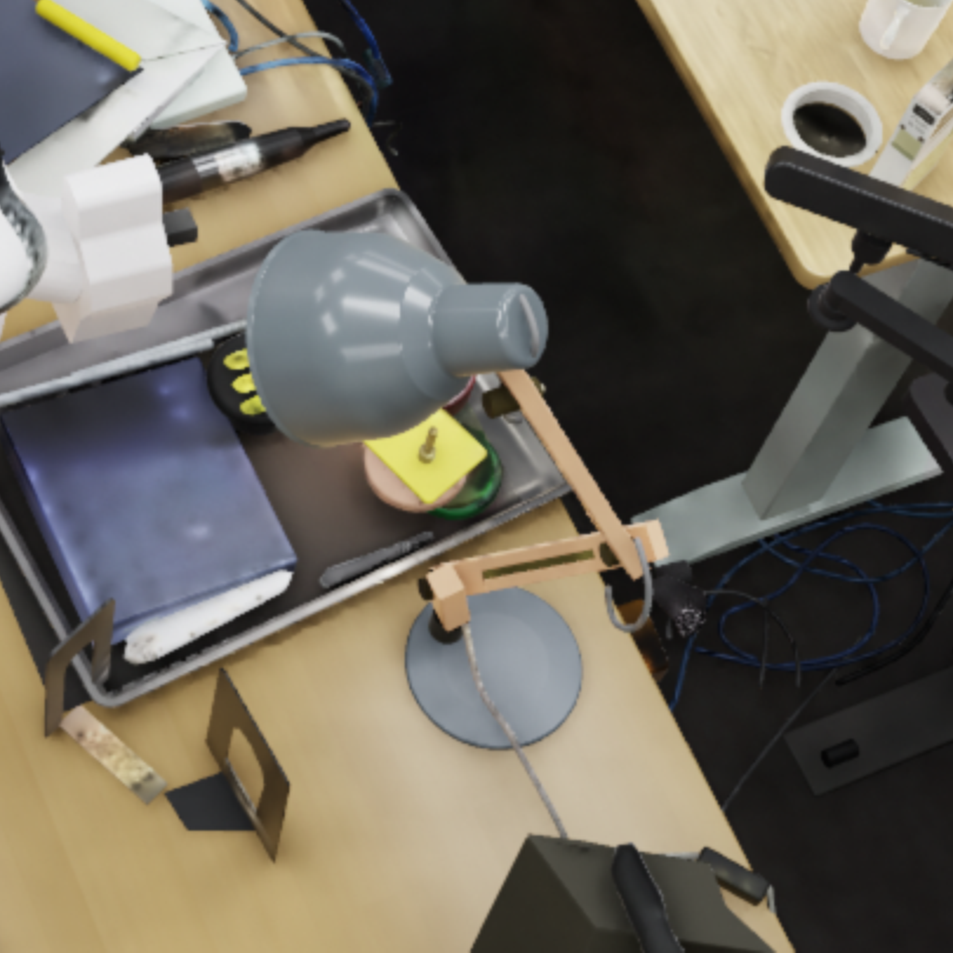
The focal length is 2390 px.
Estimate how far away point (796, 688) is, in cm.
269.5
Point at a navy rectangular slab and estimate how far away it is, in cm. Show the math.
Position in the image: (137, 507)
Edges: (43, 538), (241, 449)
Size in pixels = √((241 - 43)² + (538 - 449)²) = 217 px
Real size ≈ 18.0 cm
Depth = focal length · real size / size in pixels = 2390 · 18.0 / 217 = 198.2 cm
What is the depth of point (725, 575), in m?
2.759
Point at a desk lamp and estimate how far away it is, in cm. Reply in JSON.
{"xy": [323, 295], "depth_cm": 152.4}
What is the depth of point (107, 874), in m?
1.799
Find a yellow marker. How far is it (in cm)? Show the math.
Position in the image: (92, 38)
Edges: (37, 2), (138, 65)
Size in pixels = √((138 - 37)² + (65 - 2)²) = 119 px
Real size ≈ 10.7 cm
Depth = focal length · real size / size in pixels = 2390 · 10.7 / 119 = 214.9 cm
